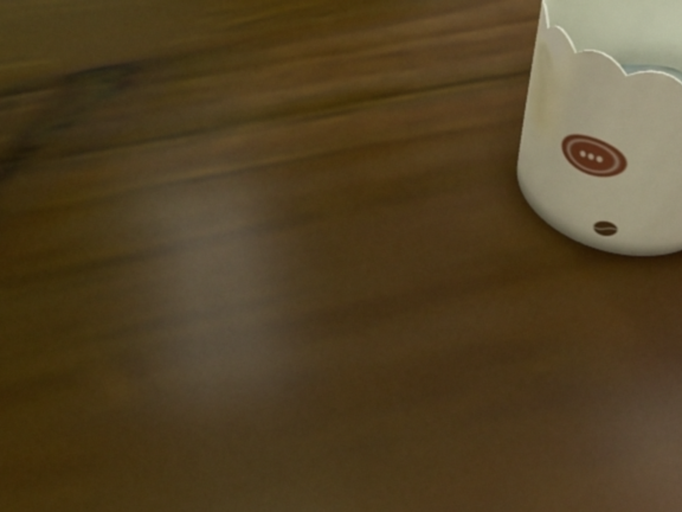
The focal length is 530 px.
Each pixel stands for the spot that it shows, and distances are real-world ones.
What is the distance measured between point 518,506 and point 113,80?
16.8cm

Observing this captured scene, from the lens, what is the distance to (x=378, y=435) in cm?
9.8

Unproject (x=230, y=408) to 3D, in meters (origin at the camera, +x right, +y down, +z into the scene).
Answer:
(-0.021, 0.029, 0.104)

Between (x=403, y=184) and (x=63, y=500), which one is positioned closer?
(x=63, y=500)

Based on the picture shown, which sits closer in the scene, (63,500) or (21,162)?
(63,500)

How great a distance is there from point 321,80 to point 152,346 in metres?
0.099

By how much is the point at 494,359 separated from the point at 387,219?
0.044m

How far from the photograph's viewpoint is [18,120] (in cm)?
16.5

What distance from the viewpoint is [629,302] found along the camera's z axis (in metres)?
0.112

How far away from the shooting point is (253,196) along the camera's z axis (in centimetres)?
13.9

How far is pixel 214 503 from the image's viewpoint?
0.306ft

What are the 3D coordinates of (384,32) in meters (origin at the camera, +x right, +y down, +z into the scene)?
(0.015, -0.078, 0.185)

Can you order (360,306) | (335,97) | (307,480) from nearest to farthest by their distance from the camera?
(307,480)
(360,306)
(335,97)

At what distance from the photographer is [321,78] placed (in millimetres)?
170

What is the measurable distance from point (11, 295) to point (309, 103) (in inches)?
3.67

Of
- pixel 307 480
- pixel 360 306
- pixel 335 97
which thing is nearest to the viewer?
pixel 307 480

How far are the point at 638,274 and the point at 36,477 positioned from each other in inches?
5.03

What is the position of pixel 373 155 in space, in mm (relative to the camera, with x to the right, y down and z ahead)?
(9, -28, 146)

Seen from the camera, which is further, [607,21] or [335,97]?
[335,97]

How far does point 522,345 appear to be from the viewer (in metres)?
0.107

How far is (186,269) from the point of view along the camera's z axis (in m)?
0.126

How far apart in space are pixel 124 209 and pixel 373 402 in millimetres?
82

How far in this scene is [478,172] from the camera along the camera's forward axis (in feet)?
0.456
